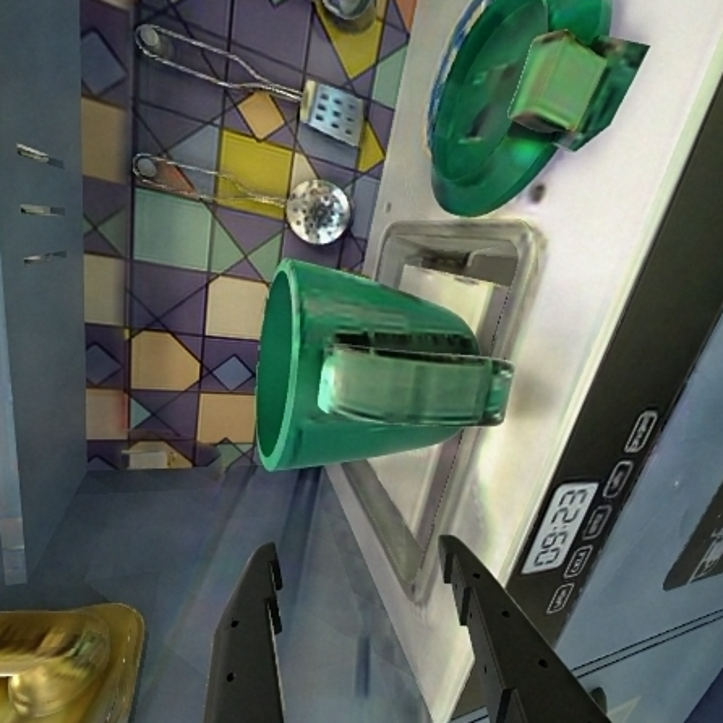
what depth is the blue door at pixel (667, 691) at
Write numbers in words. Three hundred twenty-two millimetres.
So how far away from us is the silver skimmer at pixel (328, 206) in this picture? Write numbers in words. Two hundred eighty-four millimetres.
What's the distance from my viewpoint to the green container at pixel (334, 397)? Write numbers in words. One hundred eighteen millimetres.
Work out how far the spot at (425, 308) is from the camera's viewpoint. Write numbers in words. One hundred sixty-nine millimetres.
Which one is deeper in the image, the spot at (686, 709) or the gold telephone handset at pixel (68, 654)? The spot at (686, 709).
